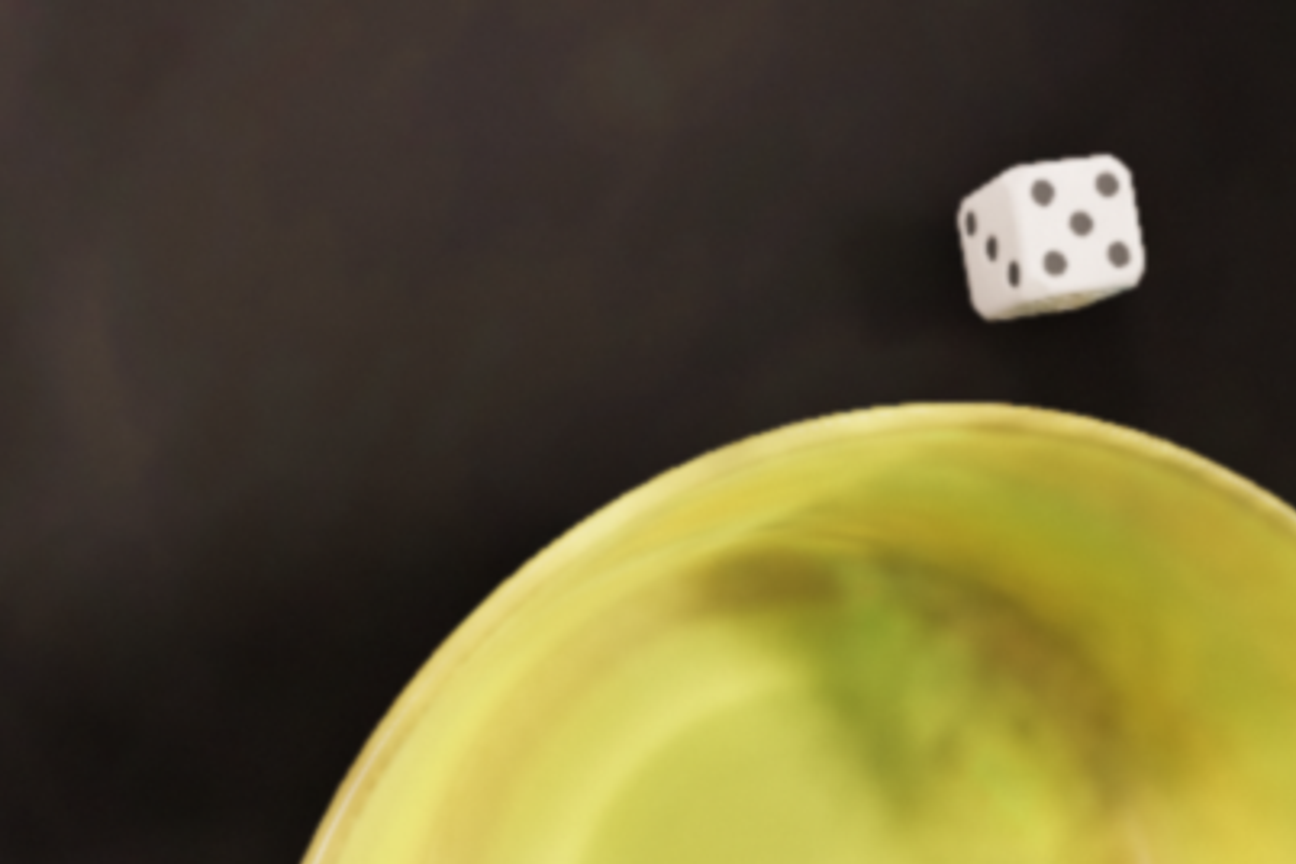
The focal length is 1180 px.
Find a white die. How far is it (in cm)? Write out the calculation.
Location: (1036, 236)
Opposite edges: (964, 250), (1137, 221)
Apparent size = sqrt((1137 - 964)**2 + (250 - 221)**2) = 175 px
Actual size ~ 2.1 cm
Distance from the camera = focal length * actual size / apparent size = 1180 * 2.1 / 175 = 14.2 cm
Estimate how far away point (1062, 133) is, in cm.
15.7
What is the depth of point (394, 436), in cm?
13.8
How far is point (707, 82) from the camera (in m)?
0.147
